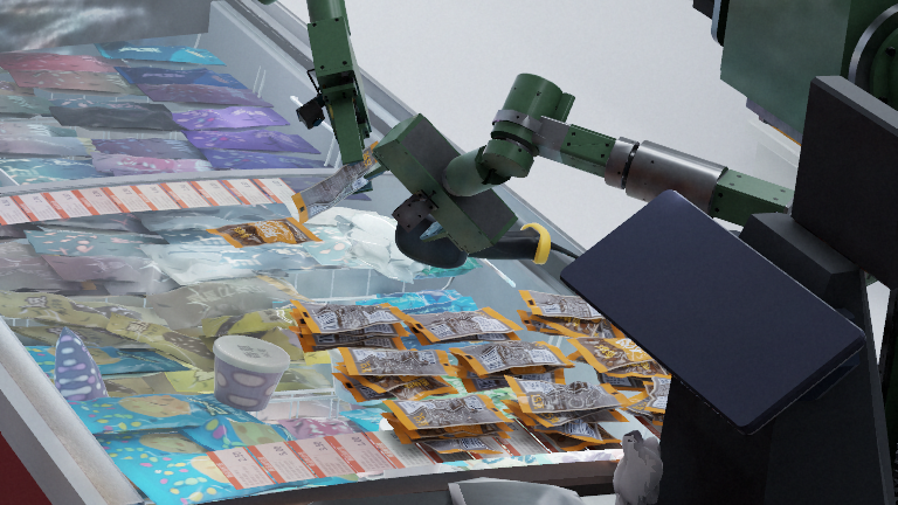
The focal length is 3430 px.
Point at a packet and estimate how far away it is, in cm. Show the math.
Pixel: (367, 364)
Endpoints: (343, 361), (448, 363)
Apparent size = sqrt((448 - 343)**2 + (363 - 361)**2) = 105 px
Real size ~ 11.3 cm
Depth = focal length * real size / apparent size = 3430 * 11.3 / 105 = 369.1 cm
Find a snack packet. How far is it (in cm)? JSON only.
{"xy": [263, 230], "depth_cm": 398.1}
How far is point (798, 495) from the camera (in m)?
2.942
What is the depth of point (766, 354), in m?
2.866
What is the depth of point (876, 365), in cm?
297.1
